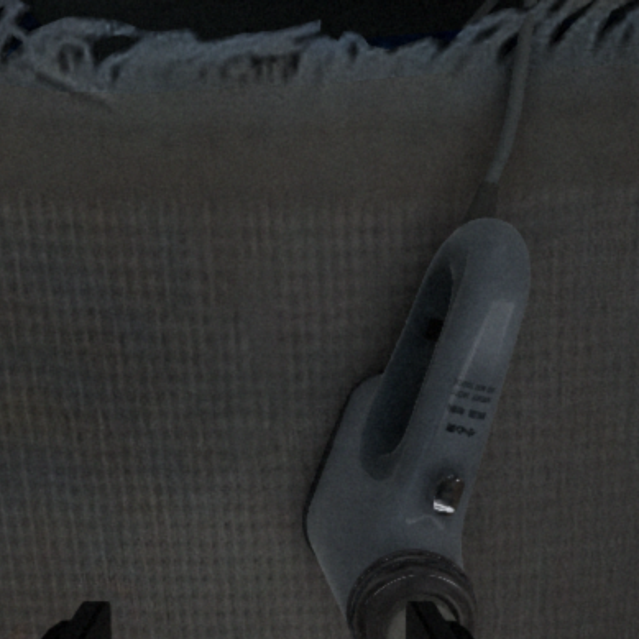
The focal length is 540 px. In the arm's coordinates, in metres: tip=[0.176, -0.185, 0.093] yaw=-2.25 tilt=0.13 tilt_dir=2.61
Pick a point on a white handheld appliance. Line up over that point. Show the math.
White handheld appliance: at (391, 496)
Where the gripper would land: (255, 446)
Offset right in the picture ≈ 0.061 m
Offset up in the picture ≈ 0.003 m
Picture right, in the arm's axes = (cos(yaw), sin(yaw)) = (cos(-2.25), sin(-2.25)) = (-0.628, -0.778)
Picture up, in the arm's axes = (-sin(yaw), cos(yaw)) = (0.778, -0.628)
Move = offset right · picture right + offset up · picture up = 0.061 · (-0.628, -0.778) + 0.003 · (0.778, -0.628) = (-0.036, -0.049) m
Target = tip + move = (0.176, -0.185) + (-0.036, -0.049) = (0.140, -0.234) m
Distance to move = √((-0.036)² + (-0.049)²) = 0.061 m
Lined up already (within 0.02 m)? 0.061 ≥ 0.02, so no
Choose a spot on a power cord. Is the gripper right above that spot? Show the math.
Power cord: at (516, 84)
Where the gripper would land: (255, 446)
Offset right in the picture ≈ 0.129 m
Offset up in the picture ≈ 0.193 m
Picture right, in the arm's axes = (cos(yaw), sin(yaw)) = (cos(-2.25), sin(-2.25)) = (-0.628, -0.778)
Picture up, in the arm's axes = (-sin(yaw), cos(yaw)) = (0.778, -0.628)
Move = offset right · picture right + offset up · picture up = 0.129 · (-0.628, -0.778) + 0.193 · (0.778, -0.628) = (0.069, -0.222) m
Target = tip + move = (0.176, -0.185) + (0.069, -0.222) = (0.245, -0.407) m
Distance to move = √(0.069² + (-0.222)²) = 0.232 m
Lined up (within 0.02 m)? 0.232 ≥ 0.02, so no
